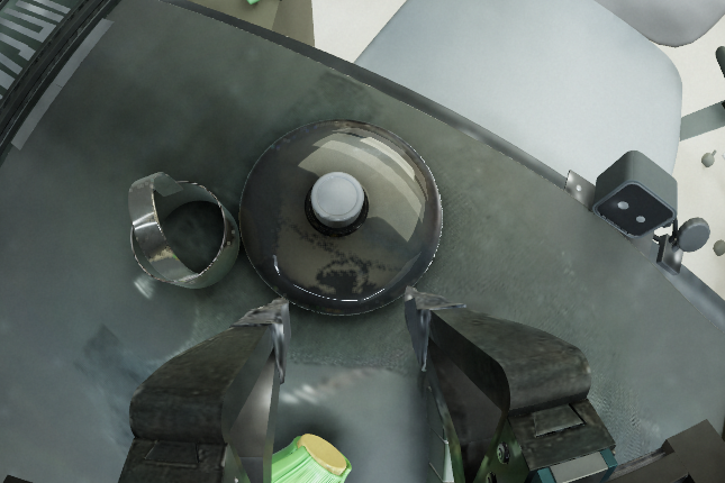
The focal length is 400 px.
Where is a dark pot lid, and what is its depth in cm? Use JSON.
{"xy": [325, 228], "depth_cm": 20.8}
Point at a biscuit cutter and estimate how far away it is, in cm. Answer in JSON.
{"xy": [159, 251], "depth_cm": 15.9}
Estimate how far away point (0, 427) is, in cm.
19.8
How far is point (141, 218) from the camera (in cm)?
15.4
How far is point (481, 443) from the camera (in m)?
0.092
